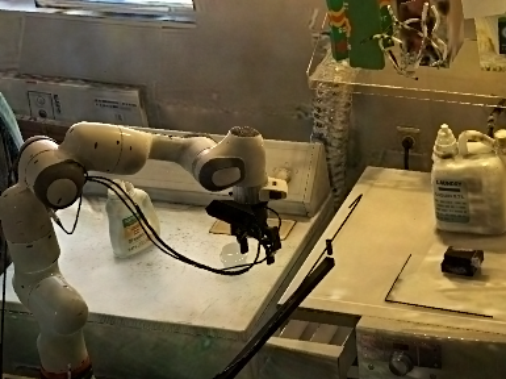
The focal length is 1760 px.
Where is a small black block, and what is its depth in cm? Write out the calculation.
Location: (455, 259)
Edge pixels: (444, 259), (481, 264)
Apparent size = √((481 - 444)² + (264 - 259)²) = 37 px
Actual size ≈ 9.3 cm
Distance from the camera = focal length · actual size / apparent size = 1760 · 9.3 / 37 = 442.4 cm
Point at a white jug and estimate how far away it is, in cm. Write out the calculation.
Location: (465, 204)
Edge pixels: (473, 130), (473, 232)
Apparent size = 232 - 130 = 102 px
Actual size ≈ 26.4 cm
Distance from the camera = focal length · actual size / apparent size = 1760 · 26.4 / 102 = 455.5 cm
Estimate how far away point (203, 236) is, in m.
4.74
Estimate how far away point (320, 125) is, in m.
4.85
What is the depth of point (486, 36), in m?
4.55
